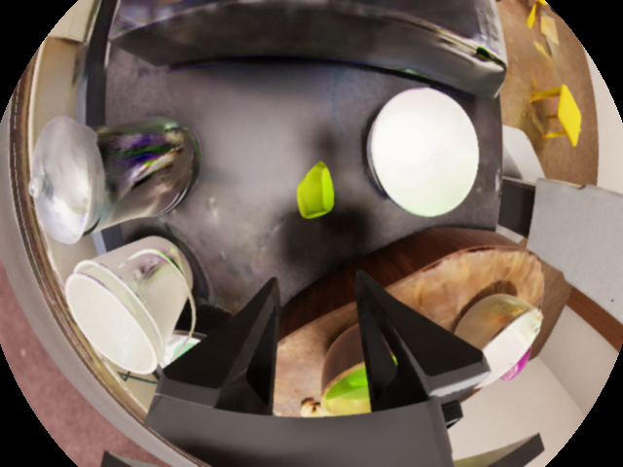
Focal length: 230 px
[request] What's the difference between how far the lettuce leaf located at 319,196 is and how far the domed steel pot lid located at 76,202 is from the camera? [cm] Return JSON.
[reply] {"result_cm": 14.5}
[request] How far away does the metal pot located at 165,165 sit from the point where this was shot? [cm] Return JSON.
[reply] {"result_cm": 14.9}
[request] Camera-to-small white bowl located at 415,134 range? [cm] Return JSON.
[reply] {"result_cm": 20.8}
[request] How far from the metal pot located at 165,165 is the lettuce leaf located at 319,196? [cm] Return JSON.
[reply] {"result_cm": 14.8}
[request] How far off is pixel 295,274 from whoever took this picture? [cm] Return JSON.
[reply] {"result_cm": 26.3}
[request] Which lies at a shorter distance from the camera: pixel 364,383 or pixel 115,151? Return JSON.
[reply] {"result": "pixel 115,151"}
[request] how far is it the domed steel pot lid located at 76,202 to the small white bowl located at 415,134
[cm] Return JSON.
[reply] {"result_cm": 29.3}
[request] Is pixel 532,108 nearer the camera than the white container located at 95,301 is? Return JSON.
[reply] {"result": false}
